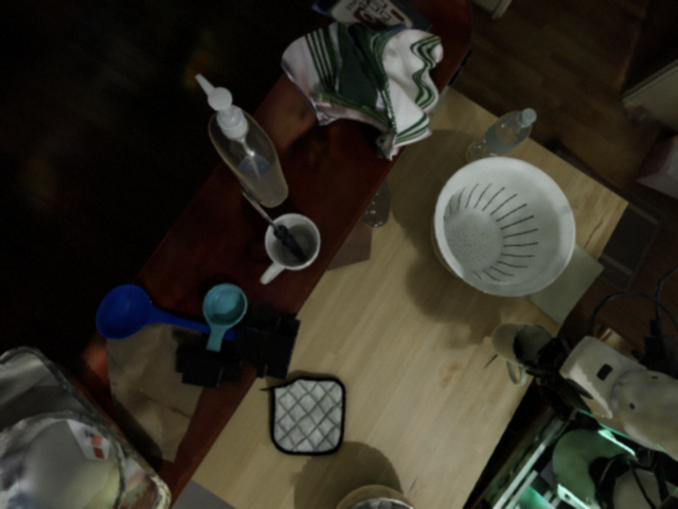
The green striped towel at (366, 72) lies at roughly 45.5 cm from the camera.
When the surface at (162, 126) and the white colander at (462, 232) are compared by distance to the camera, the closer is the white colander at (462, 232).
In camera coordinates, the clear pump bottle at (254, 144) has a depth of 39.9 cm.
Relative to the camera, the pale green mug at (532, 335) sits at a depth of 66.6 cm.
